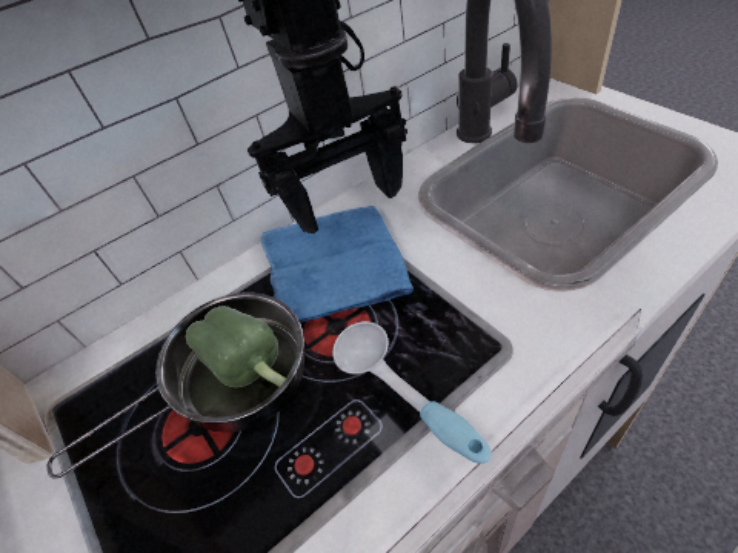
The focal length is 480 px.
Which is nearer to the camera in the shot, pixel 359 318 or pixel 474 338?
pixel 474 338

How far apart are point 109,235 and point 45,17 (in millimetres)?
141

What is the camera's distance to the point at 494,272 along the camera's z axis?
379 millimetres

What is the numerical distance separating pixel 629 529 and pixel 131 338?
83.9 cm

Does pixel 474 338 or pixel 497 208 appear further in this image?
pixel 497 208

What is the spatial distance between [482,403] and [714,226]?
246 mm

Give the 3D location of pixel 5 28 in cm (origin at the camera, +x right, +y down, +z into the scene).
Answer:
(-18.9, -12.9, 25.6)

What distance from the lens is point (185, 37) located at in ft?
1.020

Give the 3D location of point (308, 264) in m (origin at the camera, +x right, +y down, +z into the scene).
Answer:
(-0.050, -0.010, 0.400)

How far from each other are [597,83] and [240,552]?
54.1 centimetres

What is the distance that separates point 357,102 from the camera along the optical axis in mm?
305

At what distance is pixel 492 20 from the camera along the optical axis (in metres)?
0.472

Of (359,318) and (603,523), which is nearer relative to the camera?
(359,318)

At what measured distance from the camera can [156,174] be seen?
1.140 ft

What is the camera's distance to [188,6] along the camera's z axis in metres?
0.303

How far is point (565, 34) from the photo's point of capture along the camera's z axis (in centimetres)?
51.5

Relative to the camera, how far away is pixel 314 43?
0.825 ft
